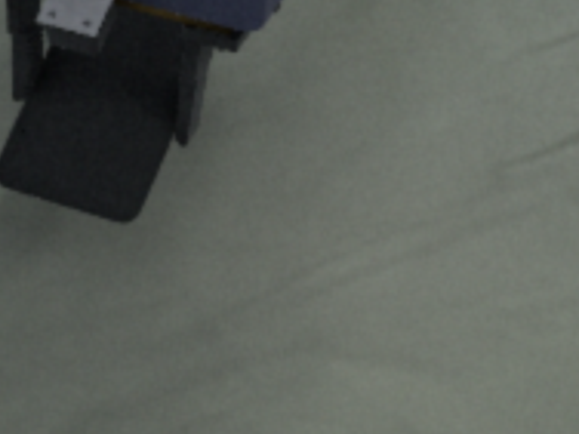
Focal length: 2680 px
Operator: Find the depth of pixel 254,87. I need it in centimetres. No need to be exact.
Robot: roughly 130 cm
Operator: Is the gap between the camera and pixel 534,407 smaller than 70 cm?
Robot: no
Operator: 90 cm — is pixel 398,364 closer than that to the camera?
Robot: no
